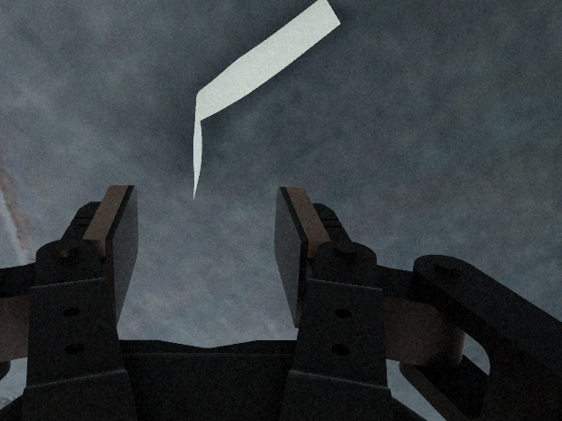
The z-distance from the camera to the surface at <529, 406> is 0.091 m.
The image puts the surface at <497, 391> at a depth of 0.097 m.
From where the picture was taken, the surface at <1, 317> is about 0.102 m away.
Between the surface at <118, 274> and the surface at <537, 398>, the one lying at greater depth is the surface at <118, 274>.
